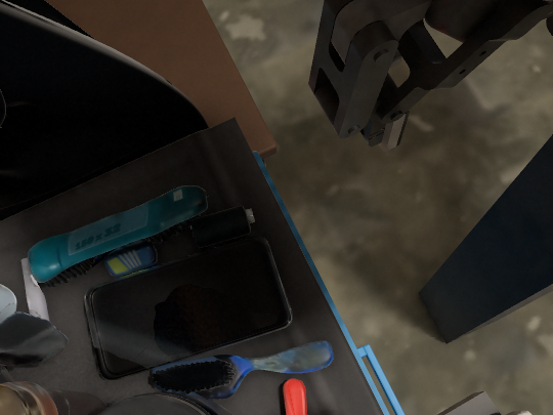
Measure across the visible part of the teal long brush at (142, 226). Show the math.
Real size ≈ 16.3 cm
Edges: (30, 270), (206, 202)
Size in the image = √((206 - 30)² + (270 - 202)²) = 189 px
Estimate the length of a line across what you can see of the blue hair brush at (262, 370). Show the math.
Real size ≈ 14.8 cm
Edges: (154, 385), (331, 362)
Size in the image = √((331 - 154)² + (385 - 362)²) = 178 px
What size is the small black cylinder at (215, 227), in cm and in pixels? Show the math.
Real size ≈ 5.7 cm
Edges: (192, 234), (253, 217)
Size in the image = √((253 - 192)² + (234 - 217)²) = 63 px
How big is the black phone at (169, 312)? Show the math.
Real size ≈ 17.2 cm
Edges: (92, 337), (280, 278)
Size in the image = √((280 - 92)² + (337 - 278)²) = 197 px
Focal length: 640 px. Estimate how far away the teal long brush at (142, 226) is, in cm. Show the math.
Depth = focal length · real size / size in the image = 640 · 16.3 / 189 = 55.2 cm
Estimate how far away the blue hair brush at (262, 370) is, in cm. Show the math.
Depth = focal length · real size / size in the image = 640 · 14.8 / 178 = 53.2 cm
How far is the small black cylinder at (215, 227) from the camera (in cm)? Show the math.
Depth = focal length · real size / size in the image = 640 · 5.7 / 63 = 57.9 cm
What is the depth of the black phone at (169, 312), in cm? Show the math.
Depth = focal length · real size / size in the image = 640 · 17.2 / 197 = 55.9 cm
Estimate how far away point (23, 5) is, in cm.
83.9
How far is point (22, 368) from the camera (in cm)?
57.5
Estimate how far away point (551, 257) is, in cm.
86.0
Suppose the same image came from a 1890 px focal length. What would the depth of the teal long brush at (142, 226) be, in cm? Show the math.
Depth = focal length · real size / size in the image = 1890 · 16.3 / 189 = 163.0 cm
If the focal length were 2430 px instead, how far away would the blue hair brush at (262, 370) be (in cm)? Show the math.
Depth = focal length · real size / size in the image = 2430 · 14.8 / 178 = 202.0 cm
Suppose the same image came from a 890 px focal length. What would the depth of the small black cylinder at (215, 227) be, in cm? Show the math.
Depth = focal length · real size / size in the image = 890 · 5.7 / 63 = 80.5 cm
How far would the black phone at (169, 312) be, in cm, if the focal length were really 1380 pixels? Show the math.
Depth = focal length · real size / size in the image = 1380 · 17.2 / 197 = 120.5 cm
